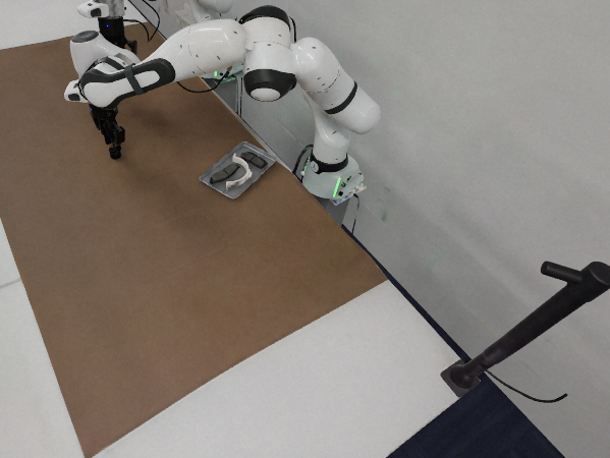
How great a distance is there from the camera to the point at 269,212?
1279 millimetres

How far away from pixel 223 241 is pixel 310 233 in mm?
247

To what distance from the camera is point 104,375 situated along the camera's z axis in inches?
36.23

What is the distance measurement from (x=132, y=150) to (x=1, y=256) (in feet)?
1.641

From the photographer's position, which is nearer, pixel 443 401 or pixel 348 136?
pixel 443 401

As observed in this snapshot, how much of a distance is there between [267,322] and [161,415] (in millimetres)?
307

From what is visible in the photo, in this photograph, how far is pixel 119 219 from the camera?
1.183m

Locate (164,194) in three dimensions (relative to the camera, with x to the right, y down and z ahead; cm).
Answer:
(-41.9, -10.1, 126.4)

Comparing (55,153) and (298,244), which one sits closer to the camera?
(298,244)

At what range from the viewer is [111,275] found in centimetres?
106.8

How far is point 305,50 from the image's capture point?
3.242 ft

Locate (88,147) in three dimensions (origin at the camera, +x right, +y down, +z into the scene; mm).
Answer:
(-699, -263, 1349)

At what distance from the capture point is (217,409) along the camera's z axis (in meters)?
0.907

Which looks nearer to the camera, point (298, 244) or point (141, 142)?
point (298, 244)

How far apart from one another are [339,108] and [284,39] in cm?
25.8

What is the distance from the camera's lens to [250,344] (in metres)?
1.006

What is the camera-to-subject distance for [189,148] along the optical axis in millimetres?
1411
